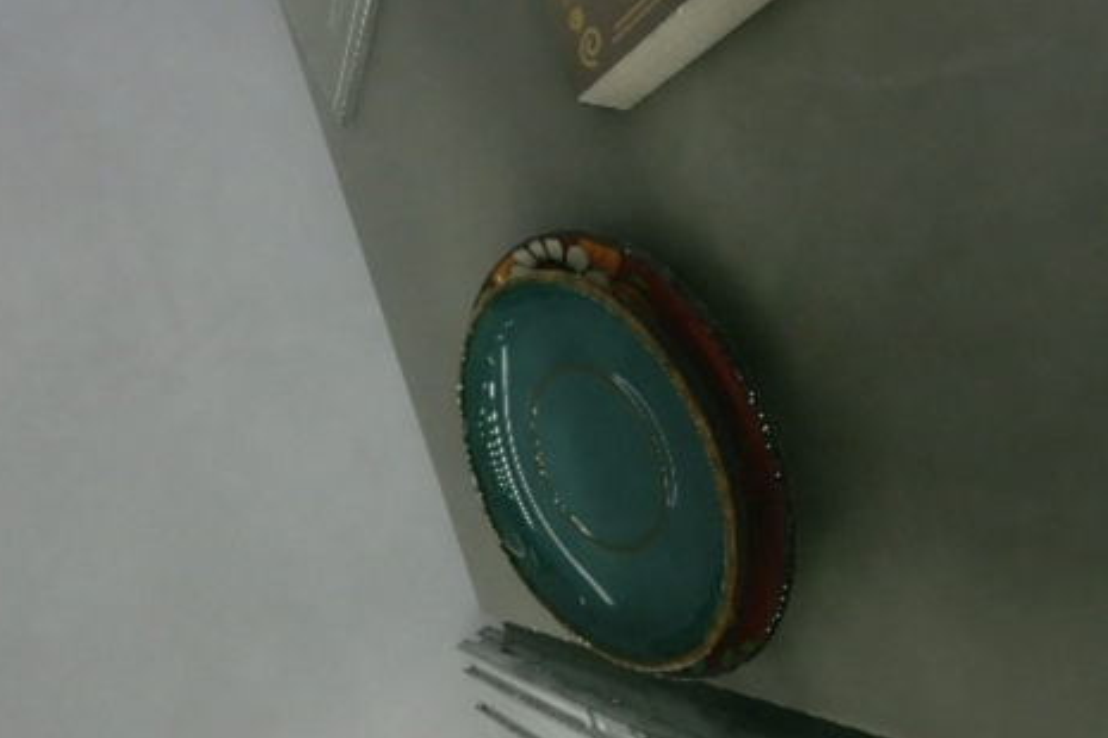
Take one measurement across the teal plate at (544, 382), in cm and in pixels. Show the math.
Actual size ≈ 13.4 cm
Opposite edges: (508, 278), (699, 659)
Apparent size = √((699 - 508)² + (659 - 278)²) = 426 px
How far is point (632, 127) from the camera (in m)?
0.16
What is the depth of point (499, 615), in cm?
31.7
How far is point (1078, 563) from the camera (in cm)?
10.3
